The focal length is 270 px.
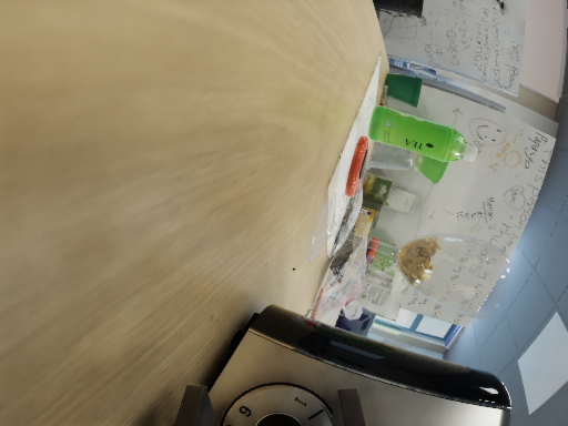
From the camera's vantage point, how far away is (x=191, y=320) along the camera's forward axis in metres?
0.10

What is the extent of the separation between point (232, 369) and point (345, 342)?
0.06 meters

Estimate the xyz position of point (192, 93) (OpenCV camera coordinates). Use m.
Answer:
(-0.024, -0.031, 0.063)

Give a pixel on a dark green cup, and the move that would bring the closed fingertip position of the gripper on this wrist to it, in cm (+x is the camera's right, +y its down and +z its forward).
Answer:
(403, 92), offset (27.7, -34.4, 45.7)

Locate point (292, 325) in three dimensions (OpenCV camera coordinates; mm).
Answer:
(4, 59, 135)

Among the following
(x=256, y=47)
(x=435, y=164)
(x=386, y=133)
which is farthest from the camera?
(x=435, y=164)

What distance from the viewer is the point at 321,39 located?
0.13 m

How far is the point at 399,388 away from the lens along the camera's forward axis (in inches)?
4.08

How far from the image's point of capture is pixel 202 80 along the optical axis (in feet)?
0.21

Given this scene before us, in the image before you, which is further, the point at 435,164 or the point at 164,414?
the point at 435,164

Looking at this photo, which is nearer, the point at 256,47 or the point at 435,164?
the point at 256,47

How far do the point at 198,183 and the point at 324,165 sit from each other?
0.524ft

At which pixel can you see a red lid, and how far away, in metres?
[358, 152], 0.353 metres

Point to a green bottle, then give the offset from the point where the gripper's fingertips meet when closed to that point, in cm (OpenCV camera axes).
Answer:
[423,130], offset (24.7, -21.3, 33.4)

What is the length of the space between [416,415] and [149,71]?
0.526 feet

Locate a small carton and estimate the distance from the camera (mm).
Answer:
(379, 192), 699 mm

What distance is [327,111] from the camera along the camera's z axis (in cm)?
18.4

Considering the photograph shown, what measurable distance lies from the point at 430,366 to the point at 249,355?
0.315 feet

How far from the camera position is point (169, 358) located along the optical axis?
87 mm

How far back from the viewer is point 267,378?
0.11m

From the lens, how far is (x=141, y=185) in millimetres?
58
